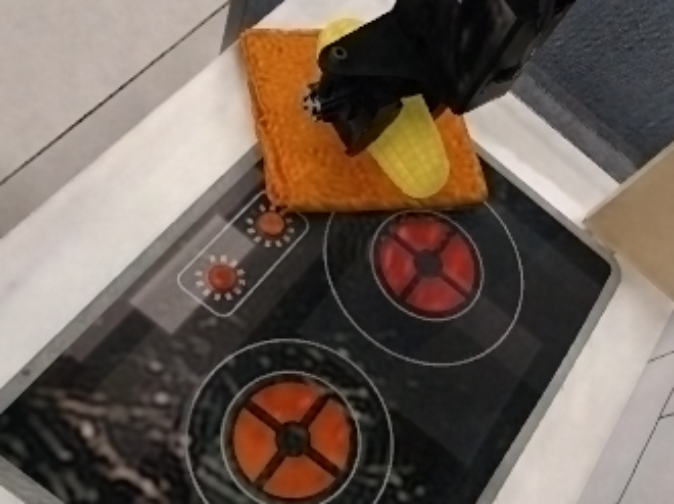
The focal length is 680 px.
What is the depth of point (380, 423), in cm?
30.6
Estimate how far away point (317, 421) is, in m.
0.297
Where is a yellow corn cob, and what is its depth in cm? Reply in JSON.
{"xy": [417, 176], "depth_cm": 29.0}
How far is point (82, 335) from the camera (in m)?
0.276
